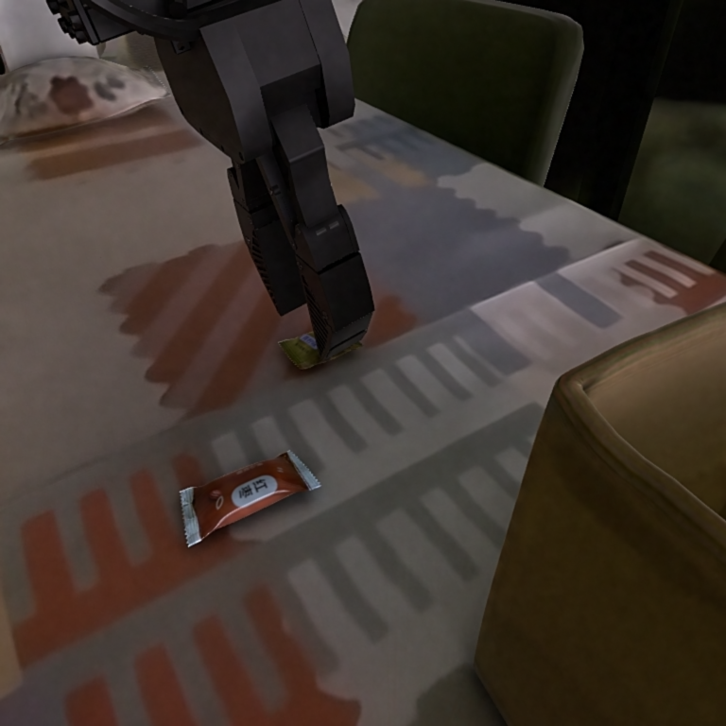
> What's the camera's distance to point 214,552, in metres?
0.275 m
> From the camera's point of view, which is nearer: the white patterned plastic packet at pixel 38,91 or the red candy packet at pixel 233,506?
The red candy packet
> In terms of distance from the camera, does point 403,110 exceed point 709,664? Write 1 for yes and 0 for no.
1
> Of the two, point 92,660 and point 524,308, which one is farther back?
Point 524,308
